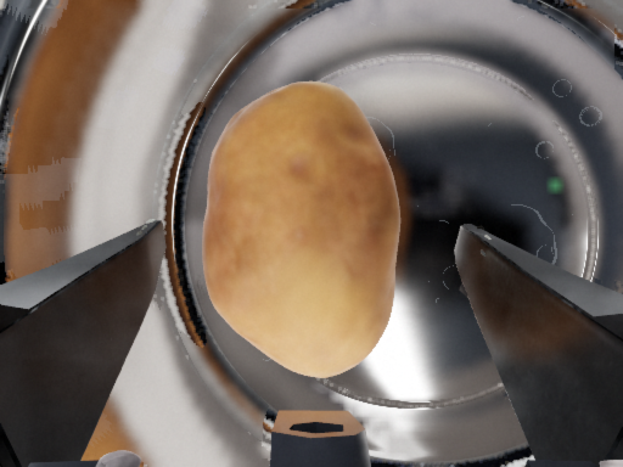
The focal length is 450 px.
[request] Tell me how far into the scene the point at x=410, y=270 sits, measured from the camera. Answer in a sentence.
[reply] The camera sees the point at x=410, y=270 at a depth of 16.5cm.
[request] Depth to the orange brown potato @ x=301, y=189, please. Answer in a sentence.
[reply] The estimated depth of the orange brown potato @ x=301, y=189 from the camera is 11.9cm.
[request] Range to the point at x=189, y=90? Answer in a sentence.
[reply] The range from the camera to the point at x=189, y=90 is 17.1cm.
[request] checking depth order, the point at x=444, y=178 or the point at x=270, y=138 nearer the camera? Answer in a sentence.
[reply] From the camera's viewpoint, the closer of the point at x=444, y=178 and the point at x=270, y=138 is the point at x=270, y=138.
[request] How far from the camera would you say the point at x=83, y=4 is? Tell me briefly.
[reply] The point at x=83, y=4 appears at a camera distance of 11.0cm.
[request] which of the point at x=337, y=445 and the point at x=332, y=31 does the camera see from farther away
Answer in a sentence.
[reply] As for the point at x=337, y=445 and the point at x=332, y=31, the farther away is the point at x=332, y=31.
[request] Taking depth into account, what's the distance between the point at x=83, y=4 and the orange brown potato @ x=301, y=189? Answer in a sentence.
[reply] The 3D distance between the point at x=83, y=4 and the orange brown potato @ x=301, y=189 comes to 7.0cm.
